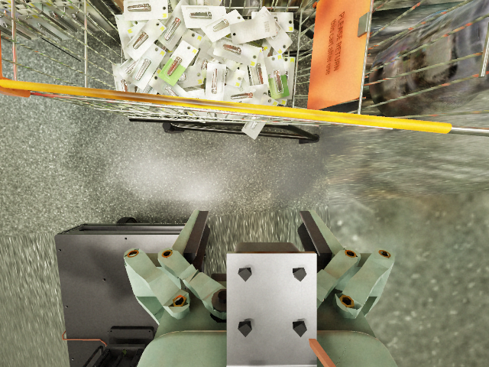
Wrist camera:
Q1. how far left right up down to get on the wire shopping cart at (x=347, y=50)
In centimetres, please.
A1. 20.4 to the right, 18.6 up

Q2. Along the approach direction, how far must the gripper still advance to reach the wire shopping cart at (x=347, y=50) (centimetres)? Leave out the unit.
A2. 32.9

Q3. Does the point at (x=115, y=94) appear on the right-hand side relative to the gripper?
A3. nope

